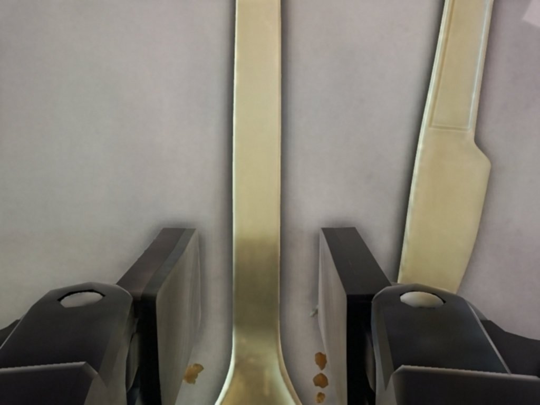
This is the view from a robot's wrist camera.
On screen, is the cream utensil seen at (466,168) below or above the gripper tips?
above

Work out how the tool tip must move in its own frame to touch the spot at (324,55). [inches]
right 0.5 inches, up 1.8 inches and forward 0.4 inches

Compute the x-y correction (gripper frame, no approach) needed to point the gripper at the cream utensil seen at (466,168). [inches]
right 1.8 inches and up 0.8 inches

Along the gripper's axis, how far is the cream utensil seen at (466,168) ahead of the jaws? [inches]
0.3 inches

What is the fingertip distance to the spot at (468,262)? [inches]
1.9 inches

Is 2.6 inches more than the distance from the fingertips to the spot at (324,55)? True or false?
true

